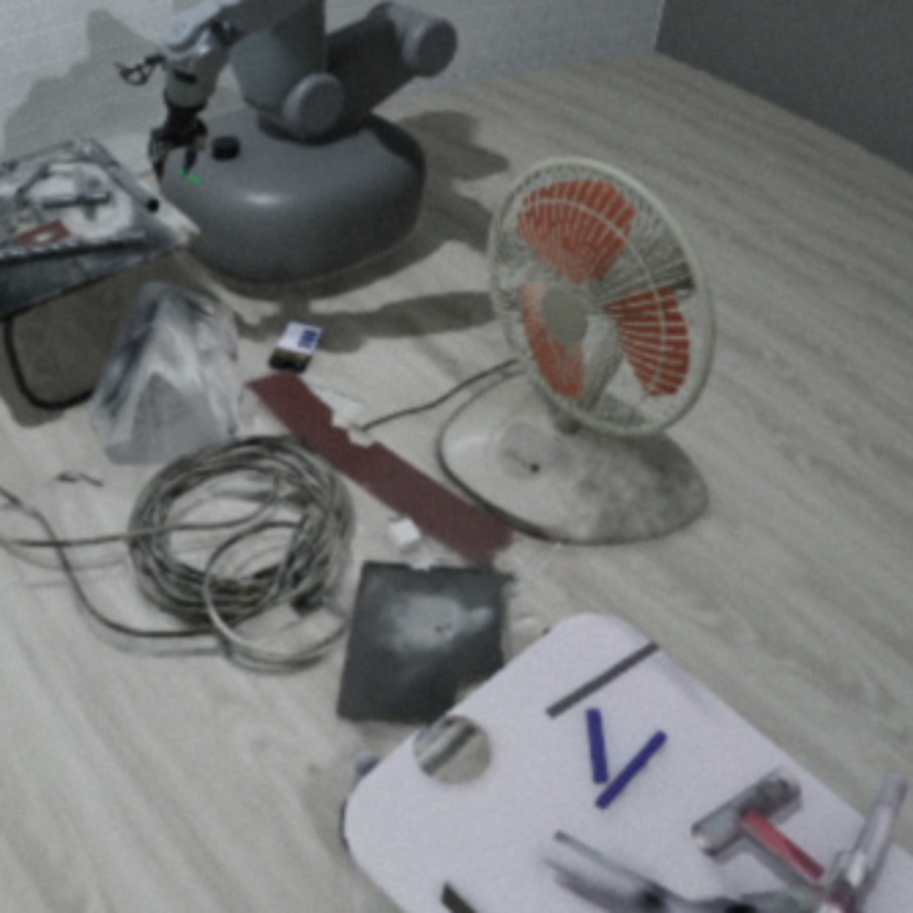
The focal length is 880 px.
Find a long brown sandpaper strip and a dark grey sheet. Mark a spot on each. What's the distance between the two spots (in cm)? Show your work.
Long brown sandpaper strip: at (337, 446), depth ~ 149.7 cm
Dark grey sheet: at (397, 654), depth ~ 120.7 cm
Offset across the image ~ 32.9 cm
Depth offset = 149.7 - 120.7 = 29.0 cm
Total distance = sqrt(offset across the image**2 + depth offset**2) = sqrt(32.9**2 + 29.0**2) = 43.9 cm
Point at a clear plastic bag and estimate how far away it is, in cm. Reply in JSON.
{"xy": [173, 405], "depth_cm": 137.7}
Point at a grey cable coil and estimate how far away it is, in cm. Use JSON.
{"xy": [222, 589], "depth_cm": 122.1}
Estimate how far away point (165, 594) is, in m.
1.21
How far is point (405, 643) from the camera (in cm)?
122.3
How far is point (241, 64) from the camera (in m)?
1.56
